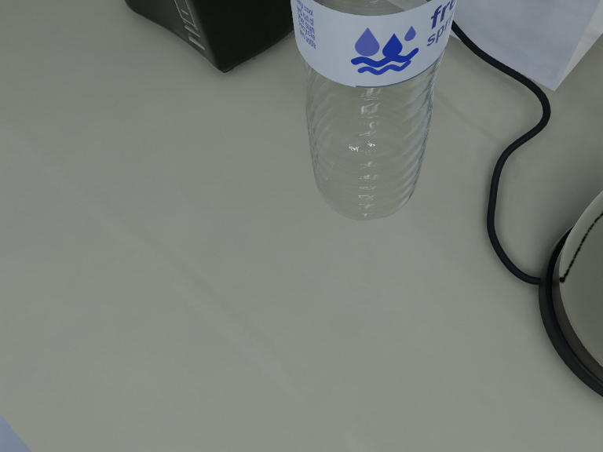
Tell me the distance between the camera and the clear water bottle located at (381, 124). 13.1 inches.
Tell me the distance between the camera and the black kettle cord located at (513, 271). 17.0 inches.
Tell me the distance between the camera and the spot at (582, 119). 19.2 inches.
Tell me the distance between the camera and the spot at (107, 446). 16.1 inches.
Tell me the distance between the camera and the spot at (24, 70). 22.4 inches.
